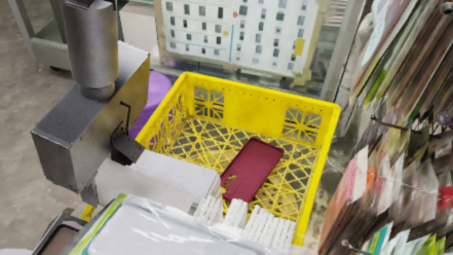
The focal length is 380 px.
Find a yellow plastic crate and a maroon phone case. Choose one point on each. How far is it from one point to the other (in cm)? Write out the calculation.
Yellow plastic crate: at (256, 110), depth ≈ 77.5 cm
Maroon phone case: at (253, 159), depth ≈ 76.5 cm
Difference in the image plane ≈ 10.2 cm
Depth difference = 77.5 - 76.5 = 1.0 cm
Total distance = sqrt(difference in the image plane^2 + depth difference^2) = sqrt(10.2^2 + 1.0^2) = 10.2 cm
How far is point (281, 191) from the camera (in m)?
0.722
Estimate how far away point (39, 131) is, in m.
0.358
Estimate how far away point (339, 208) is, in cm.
57.5
